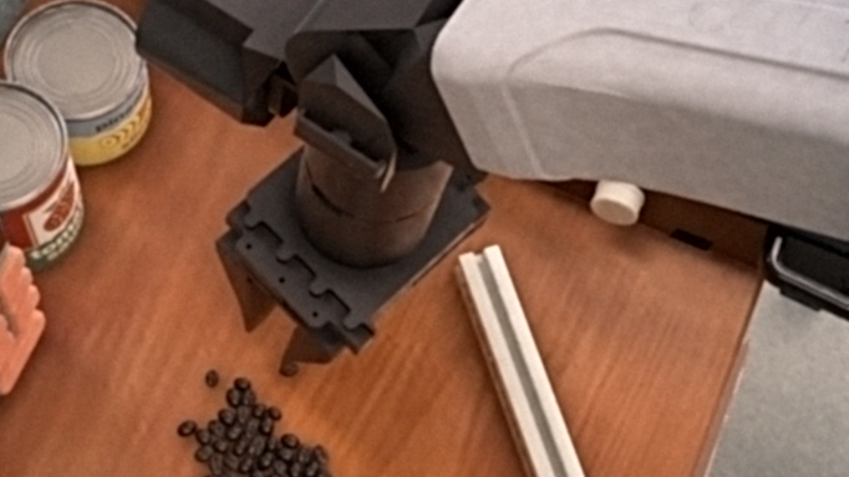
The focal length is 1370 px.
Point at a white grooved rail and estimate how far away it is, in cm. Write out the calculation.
Position in the image: (519, 386)
Edge pixels: (496, 389), (545, 372)
Size in the image = √((545 - 496)² + (389 - 372)²) = 52 px
Real size ≈ 2.6 cm
Depth = focal length · real size / size in the image = 1370 · 2.6 / 52 = 68.5 cm
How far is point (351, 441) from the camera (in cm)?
66.8
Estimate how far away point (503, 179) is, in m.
0.730
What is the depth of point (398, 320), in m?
0.694
